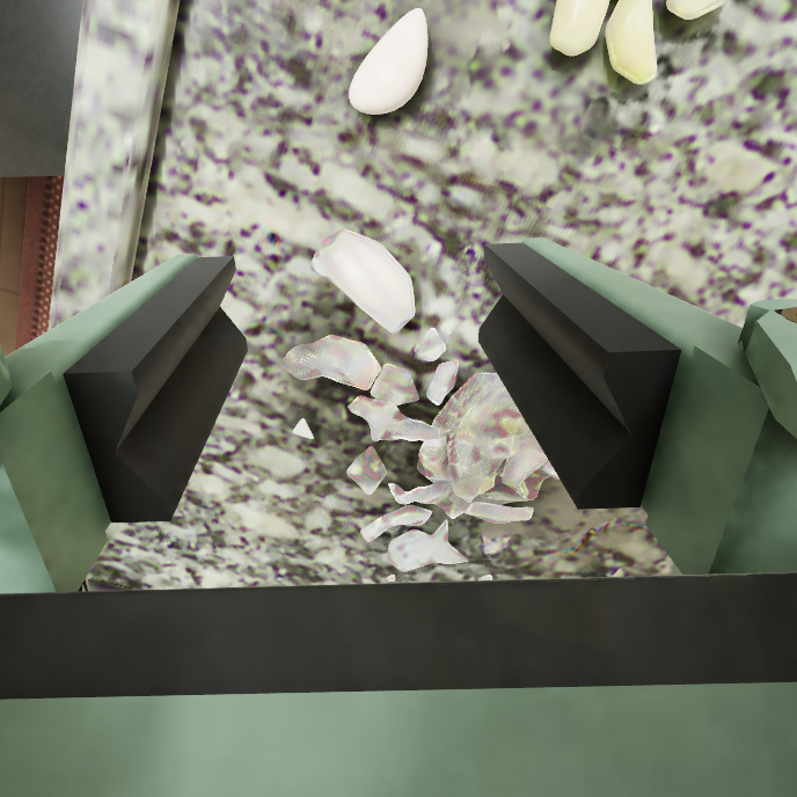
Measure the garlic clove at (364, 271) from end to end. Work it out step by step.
Real size ~ 3.4 cm
Edge pixels: (323, 238), (414, 310)
Apparent size = sqrt((414 - 323)**2 + (310 - 238)**2) = 116 px
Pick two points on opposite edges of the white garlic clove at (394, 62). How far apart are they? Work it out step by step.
Real size ~ 1.4 cm
Edge pixels: (373, 47), (420, 82)
Apparent size = sqrt((420 - 373)**2 + (82 - 47)**2) = 59 px
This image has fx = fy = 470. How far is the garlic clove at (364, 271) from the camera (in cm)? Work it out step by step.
Distance = focal length * real size / apparent size = 470 * 3.4 / 116 = 13.8 cm
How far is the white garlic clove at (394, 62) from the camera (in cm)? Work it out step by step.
Distance = focal length * real size / apparent size = 470 * 1.4 / 59 = 11.2 cm
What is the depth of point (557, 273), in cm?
7.4
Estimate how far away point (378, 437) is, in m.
0.168
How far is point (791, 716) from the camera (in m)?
0.018
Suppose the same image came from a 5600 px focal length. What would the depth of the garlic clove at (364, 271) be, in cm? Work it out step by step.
Distance = focal length * real size / apparent size = 5600 * 3.4 / 116 = 164.1 cm
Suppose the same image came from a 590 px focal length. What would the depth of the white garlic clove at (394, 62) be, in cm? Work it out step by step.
Distance = focal length * real size / apparent size = 590 * 1.4 / 59 = 14.0 cm
